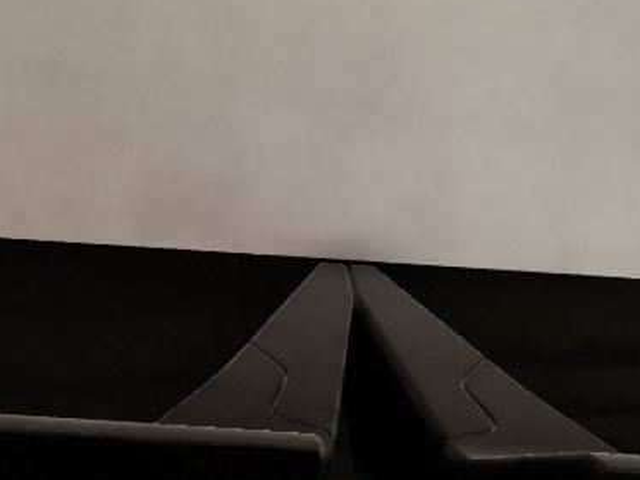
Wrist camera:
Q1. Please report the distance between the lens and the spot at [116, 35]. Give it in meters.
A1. I'd say 0.108m.

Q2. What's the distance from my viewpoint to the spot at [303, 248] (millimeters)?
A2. About 109mm from the camera.

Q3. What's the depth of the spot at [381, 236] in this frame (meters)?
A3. Estimated at 0.110m.

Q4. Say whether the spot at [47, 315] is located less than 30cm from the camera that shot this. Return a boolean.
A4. True

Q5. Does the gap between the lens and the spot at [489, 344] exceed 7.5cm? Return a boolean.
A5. True

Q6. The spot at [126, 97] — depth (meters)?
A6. 0.108m, roughly.

